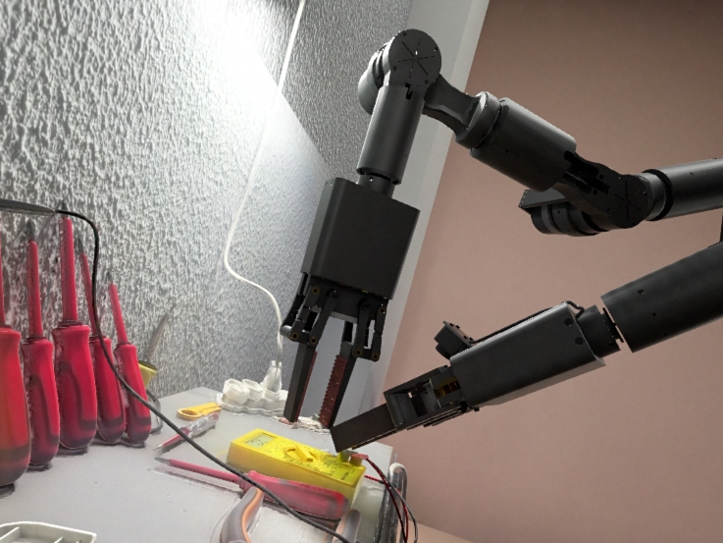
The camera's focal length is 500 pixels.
From where this photo was taken, how far away is the surface at x=476, y=129?
roughly 54.5 cm
I'm checking: the red screwdriver at x=37, y=369 further than 73 cm from the camera? (Y/N)
N
For the thin dark cable at x=187, y=438 and the surface at x=355, y=190, whose distance to the camera is larger?
the surface at x=355, y=190
What is the distance between the camera and the surface at x=458, y=519?
roughly 215.0 cm
What distance is there between the red screwdriver at x=37, y=369 and the thin dark cable at x=187, y=438?
roughly 14.6 cm
